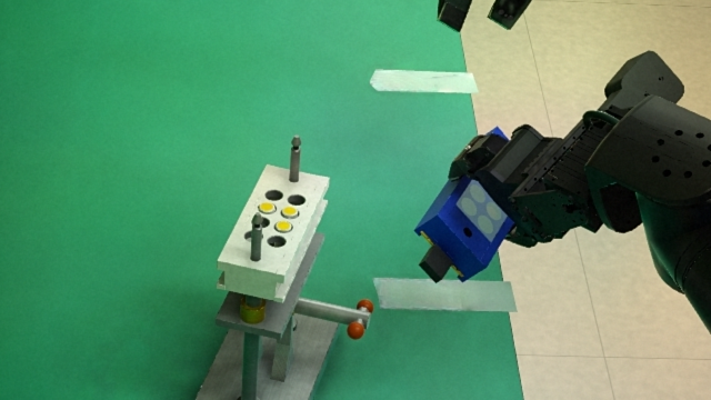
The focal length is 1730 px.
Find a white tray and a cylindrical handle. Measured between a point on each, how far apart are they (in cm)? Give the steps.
White tray: at (246, 277), depth ≈ 148.1 cm
Cylindrical handle: at (327, 310), depth ≈ 157.3 cm
Difference in the image plane ≈ 7.6 cm
Depth difference = 157.3 − 148.1 = 9.2 cm
Straight-line distance = √(difference in the image plane² + depth difference²) = √(7.6² + 9.2²) = 11.9 cm
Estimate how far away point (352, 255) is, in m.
1.809
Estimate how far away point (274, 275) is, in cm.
147.2
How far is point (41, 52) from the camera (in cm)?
207.2
